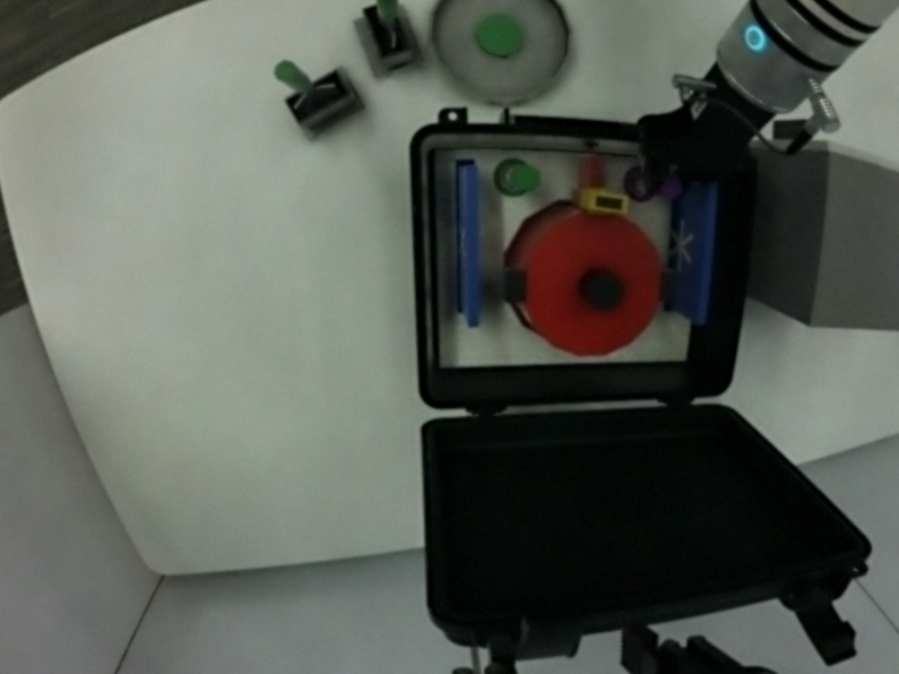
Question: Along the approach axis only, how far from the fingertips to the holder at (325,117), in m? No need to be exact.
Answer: Around 0.20 meters

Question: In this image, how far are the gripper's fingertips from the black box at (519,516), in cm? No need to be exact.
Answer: Around 17 centimeters

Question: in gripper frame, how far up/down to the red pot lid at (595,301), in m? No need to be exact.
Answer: Up by 0.18 meters

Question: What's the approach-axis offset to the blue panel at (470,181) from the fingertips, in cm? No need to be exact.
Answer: Around 15 centimeters

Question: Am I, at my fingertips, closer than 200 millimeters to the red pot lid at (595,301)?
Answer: No

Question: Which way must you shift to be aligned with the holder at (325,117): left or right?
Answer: Left

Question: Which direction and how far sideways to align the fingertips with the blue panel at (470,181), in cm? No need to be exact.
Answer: Left by 2 centimeters

